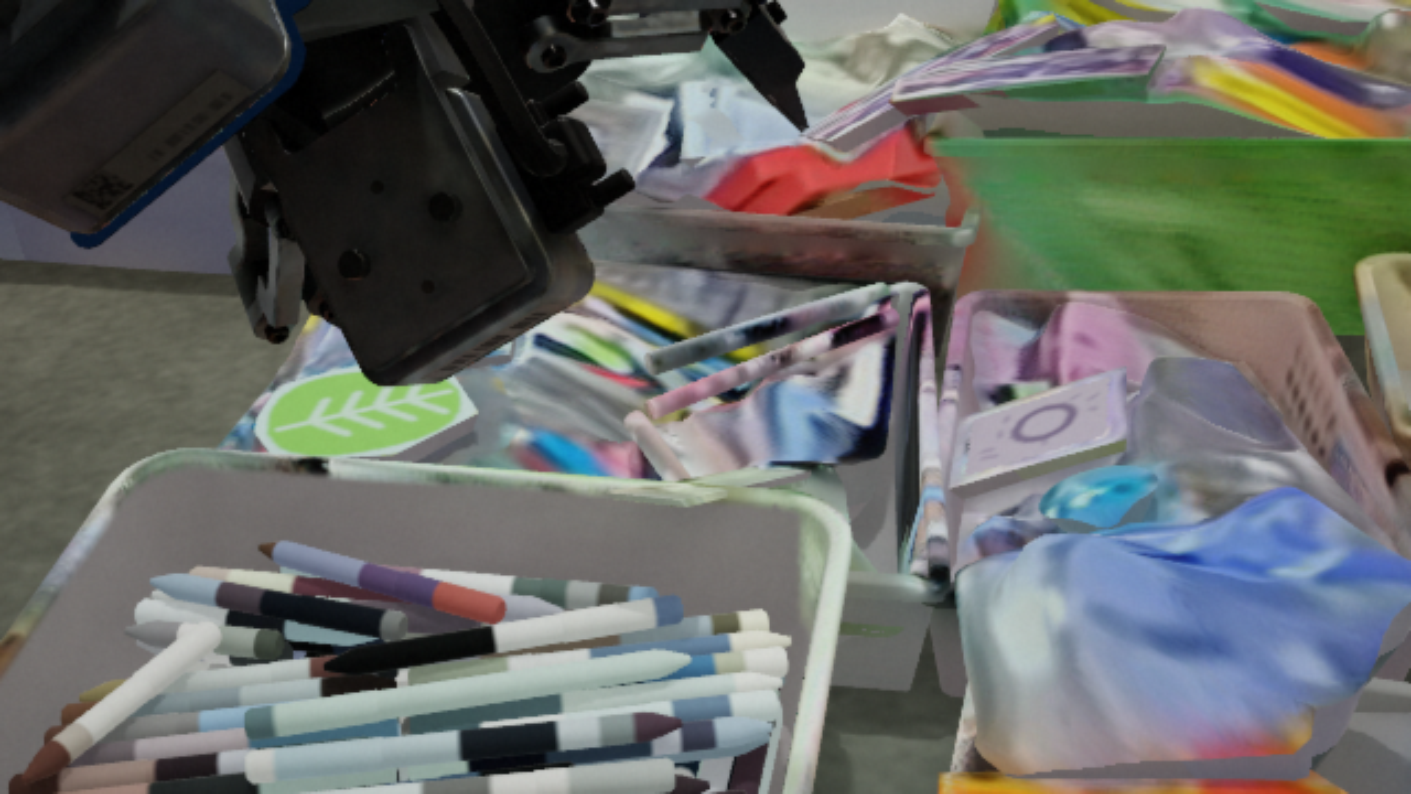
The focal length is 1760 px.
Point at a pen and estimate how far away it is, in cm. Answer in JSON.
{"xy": [569, 623], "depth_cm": 58.1}
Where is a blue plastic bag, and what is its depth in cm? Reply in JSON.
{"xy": [1251, 645], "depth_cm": 53.6}
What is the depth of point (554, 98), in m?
0.311
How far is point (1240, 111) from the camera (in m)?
0.802
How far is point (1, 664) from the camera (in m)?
0.552
